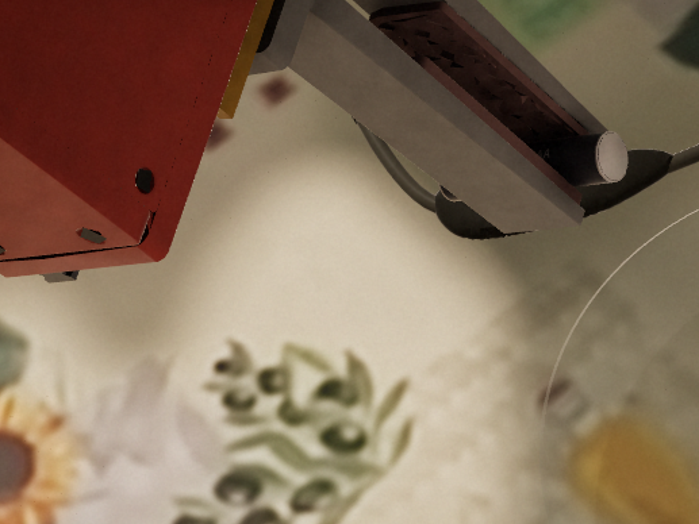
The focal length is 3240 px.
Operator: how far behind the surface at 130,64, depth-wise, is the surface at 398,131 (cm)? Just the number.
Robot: 8.8
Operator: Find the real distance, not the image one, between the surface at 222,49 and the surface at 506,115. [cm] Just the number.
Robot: 10.8
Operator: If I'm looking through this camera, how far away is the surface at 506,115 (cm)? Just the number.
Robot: 65.6
